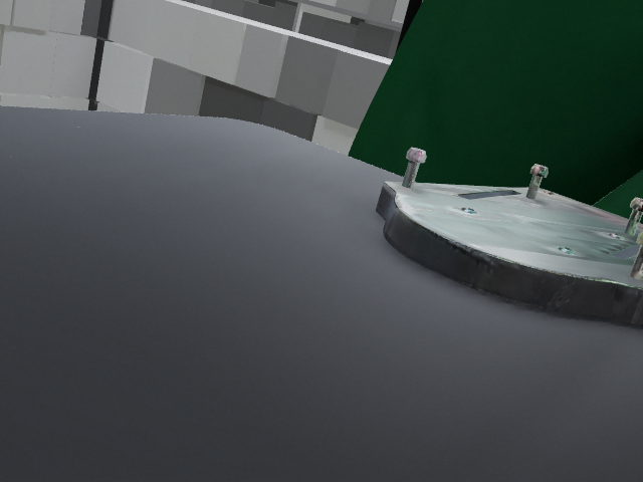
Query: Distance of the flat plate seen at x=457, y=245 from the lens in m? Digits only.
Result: 0.387
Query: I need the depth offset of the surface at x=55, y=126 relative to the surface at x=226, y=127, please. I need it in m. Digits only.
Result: -0.159
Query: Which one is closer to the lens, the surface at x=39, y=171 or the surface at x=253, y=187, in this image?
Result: surface at x=39, y=171
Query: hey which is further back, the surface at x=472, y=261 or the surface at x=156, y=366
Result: surface at x=472, y=261
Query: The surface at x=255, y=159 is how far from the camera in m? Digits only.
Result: 0.565
